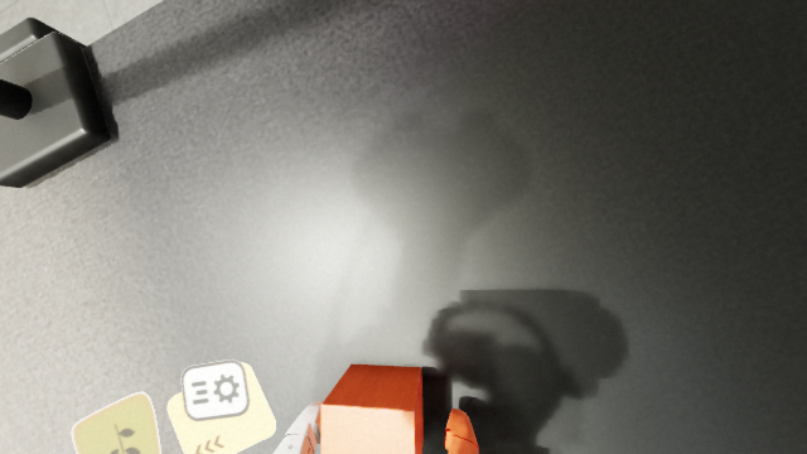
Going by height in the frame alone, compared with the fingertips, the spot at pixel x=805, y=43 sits higher.
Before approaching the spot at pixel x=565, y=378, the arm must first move 7.7 cm to the right and 0.8 cm up.
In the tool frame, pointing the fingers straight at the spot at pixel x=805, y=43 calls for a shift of 15.9 cm to the right and 11.9 cm up.
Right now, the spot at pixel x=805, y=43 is 20.7 cm from the gripper tips.
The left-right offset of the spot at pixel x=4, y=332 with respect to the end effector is 18.7 cm to the left.
